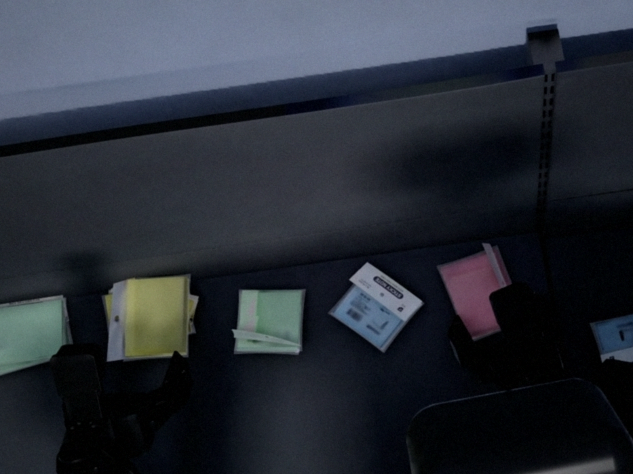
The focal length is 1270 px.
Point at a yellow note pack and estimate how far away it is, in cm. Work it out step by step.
Pixel: (164, 319)
Opposite edges: (147, 358), (149, 277)
Size in the image = sqrt((149 - 147)**2 + (358 - 277)**2) = 81 px
Actual size ~ 10.7 cm
Depth = focal length * actual size / size in the image = 1270 * 10.7 / 81 = 167.8 cm
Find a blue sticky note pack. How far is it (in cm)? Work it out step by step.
Pixel: (361, 317)
Opposite edges: (349, 288), (401, 325)
Size in the image = sqrt((401 - 349)**2 + (325 - 288)**2) = 64 px
Actual size ~ 8.2 cm
Depth = focal length * actual size / size in the image = 1270 * 8.2 / 64 = 162.7 cm
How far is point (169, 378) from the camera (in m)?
1.44
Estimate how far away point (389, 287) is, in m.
1.60
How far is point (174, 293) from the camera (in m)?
1.61
